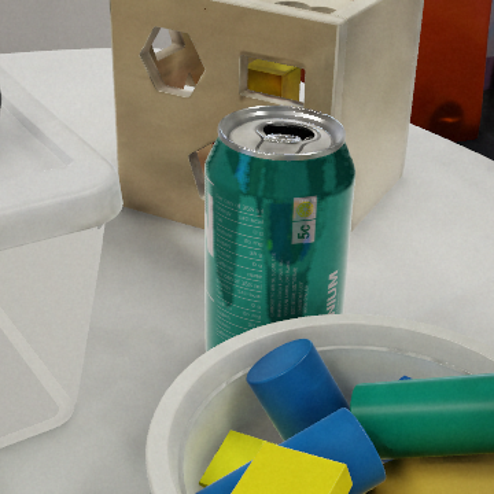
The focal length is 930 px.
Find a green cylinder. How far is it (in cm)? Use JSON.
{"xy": [428, 405], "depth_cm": 33.6}
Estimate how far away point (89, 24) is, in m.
1.922
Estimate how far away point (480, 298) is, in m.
0.520
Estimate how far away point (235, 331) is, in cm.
41.2
